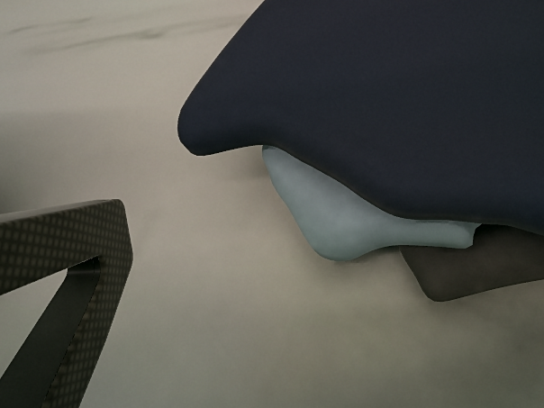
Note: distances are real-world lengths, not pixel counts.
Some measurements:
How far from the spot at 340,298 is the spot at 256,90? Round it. Roughly 8 cm.
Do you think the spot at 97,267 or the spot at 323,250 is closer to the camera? The spot at 97,267.
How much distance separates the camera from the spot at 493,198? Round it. Roughly 13 cm.
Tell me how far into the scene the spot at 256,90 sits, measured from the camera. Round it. Roughly 19 cm.
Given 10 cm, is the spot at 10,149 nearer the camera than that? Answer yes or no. No.
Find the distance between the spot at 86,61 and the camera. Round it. Roughly 34 cm.
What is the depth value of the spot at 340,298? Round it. Roughly 19 cm.
